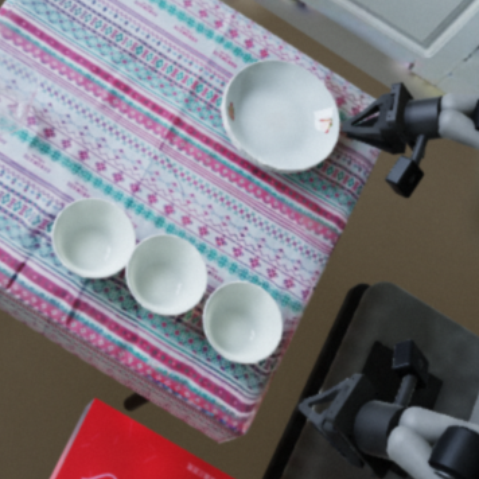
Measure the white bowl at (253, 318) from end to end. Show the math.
Physical size ~ 10.8 cm
Edge pixels: (242, 281), (242, 364)
Apparent size = 364 - 281 = 83 px
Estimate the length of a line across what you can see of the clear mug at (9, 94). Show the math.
Physical size ~ 11.1 cm
Edge pixels: (7, 52), (11, 132)
Apparent size = sqrt((11 - 7)**2 + (132 - 52)**2) = 80 px
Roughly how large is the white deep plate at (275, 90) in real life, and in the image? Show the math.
Physical size ~ 17.9 cm
Edge pixels: (238, 71), (325, 158)
Apparent size = sqrt((325 - 238)**2 + (158 - 71)**2) = 123 px
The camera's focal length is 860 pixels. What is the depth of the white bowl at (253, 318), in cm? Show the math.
Distance = focal length * physical size / apparent size = 860 * 10.8 / 83 = 111.9 cm
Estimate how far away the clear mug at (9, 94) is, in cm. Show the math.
Distance = focal length * physical size / apparent size = 860 * 11.1 / 80 = 119.3 cm
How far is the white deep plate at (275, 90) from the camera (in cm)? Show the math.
Distance = focal length * physical size / apparent size = 860 * 17.9 / 123 = 125.2 cm
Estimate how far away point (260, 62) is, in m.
1.262
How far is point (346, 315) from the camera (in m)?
1.703
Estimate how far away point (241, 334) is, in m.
1.146
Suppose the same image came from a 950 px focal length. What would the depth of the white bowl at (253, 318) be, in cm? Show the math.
Distance = focal length * physical size / apparent size = 950 * 10.8 / 83 = 123.6 cm
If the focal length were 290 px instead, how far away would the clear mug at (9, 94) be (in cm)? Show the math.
Distance = focal length * physical size / apparent size = 290 * 11.1 / 80 = 40.2 cm
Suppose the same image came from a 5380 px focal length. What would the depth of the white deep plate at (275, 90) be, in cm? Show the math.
Distance = focal length * physical size / apparent size = 5380 * 17.9 / 123 = 782.9 cm
